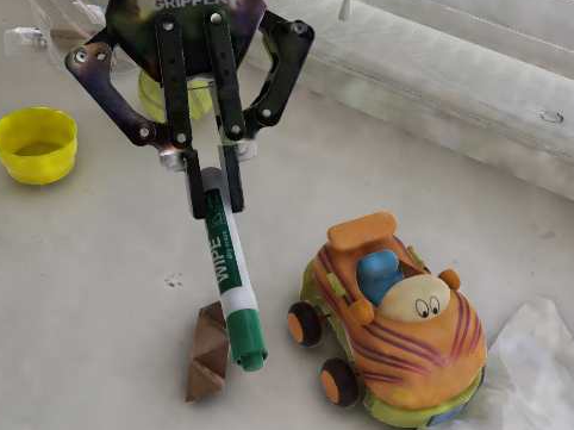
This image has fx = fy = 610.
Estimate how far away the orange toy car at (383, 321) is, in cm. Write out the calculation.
Real size ≈ 12.5 cm
Edges: (330, 227), (442, 422)
Size in the image = sqrt((442 - 330)^2 + (422 - 227)^2) = 225 px
Distance from the camera = focal length * real size / size in the image = 610 * 12.5 / 225 = 33.9 cm
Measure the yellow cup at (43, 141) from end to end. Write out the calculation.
Real size ≈ 5.7 cm
Edges: (2, 162), (76, 125)
Size in the image = sqrt((76 - 2)^2 + (162 - 125)^2) = 83 px
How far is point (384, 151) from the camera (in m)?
0.521
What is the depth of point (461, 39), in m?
0.523
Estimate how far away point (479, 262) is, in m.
0.444
